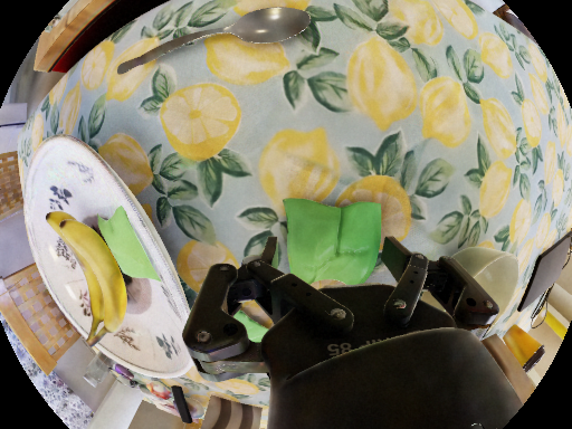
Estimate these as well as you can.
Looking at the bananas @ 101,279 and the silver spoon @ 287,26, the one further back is the bananas.
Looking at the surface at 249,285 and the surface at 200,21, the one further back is the surface at 200,21.
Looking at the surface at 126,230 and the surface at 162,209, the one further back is the surface at 162,209.
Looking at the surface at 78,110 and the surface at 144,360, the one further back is the surface at 144,360.
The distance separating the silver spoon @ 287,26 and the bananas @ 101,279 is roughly 0.335 m.
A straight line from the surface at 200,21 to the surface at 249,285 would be 0.239 m long.
